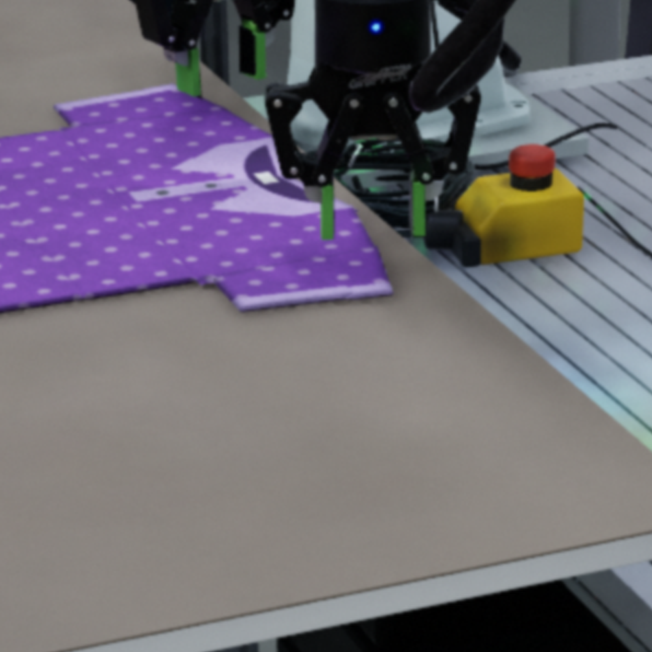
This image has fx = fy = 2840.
A string stretched from point (181, 402) to point (428, 481) would measure 0.18 m.
The distance from the camera to point (30, 186) is 2.03 m.
The z-distance from the camera to point (494, 437) is 1.65 m.
The distance between the lens and point (124, 39) is 2.37 m.
The distance from point (30, 186) to point (494, 437) is 0.52 m.
From the lens, point (428, 481) is about 1.60 m away.
The z-distance from the camera to point (529, 139) is 2.49 m.
When point (181, 402) and point (520, 210) are compared by camera distance, the farther is point (520, 210).
